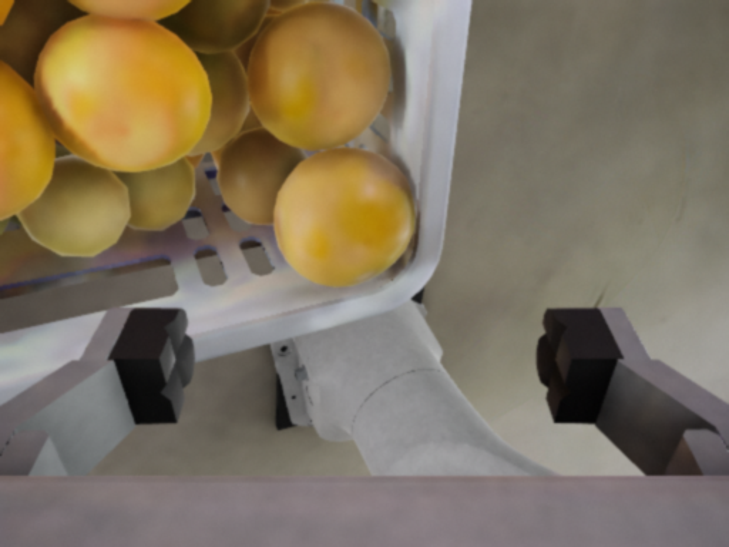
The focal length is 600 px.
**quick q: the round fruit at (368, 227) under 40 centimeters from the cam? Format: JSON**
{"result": true}

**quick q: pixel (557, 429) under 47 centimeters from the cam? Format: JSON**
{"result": false}

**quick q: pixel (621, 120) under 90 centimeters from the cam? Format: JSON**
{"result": true}

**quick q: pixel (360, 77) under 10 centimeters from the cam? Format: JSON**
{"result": false}

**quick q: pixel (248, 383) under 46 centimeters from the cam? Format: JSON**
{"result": false}

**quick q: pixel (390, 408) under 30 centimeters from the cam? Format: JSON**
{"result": false}

